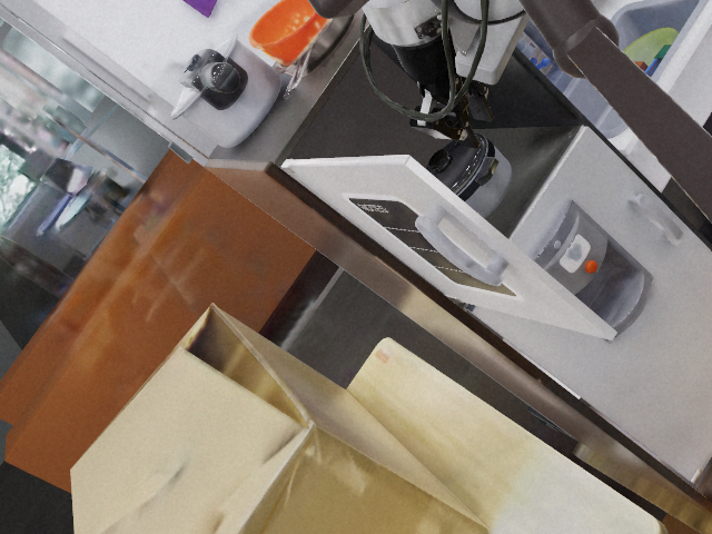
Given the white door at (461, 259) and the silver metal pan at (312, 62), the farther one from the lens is the silver metal pan.
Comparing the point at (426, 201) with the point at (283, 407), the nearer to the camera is the point at (426, 201).
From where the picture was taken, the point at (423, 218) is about 658 millimeters away.
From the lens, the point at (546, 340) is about 1037 millimeters away.
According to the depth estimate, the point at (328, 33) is 905 millimeters from the camera.
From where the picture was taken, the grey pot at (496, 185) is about 1029 millimeters away.
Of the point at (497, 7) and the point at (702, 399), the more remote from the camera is the point at (702, 399).
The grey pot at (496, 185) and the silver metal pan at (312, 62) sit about 287 millimeters from each other.
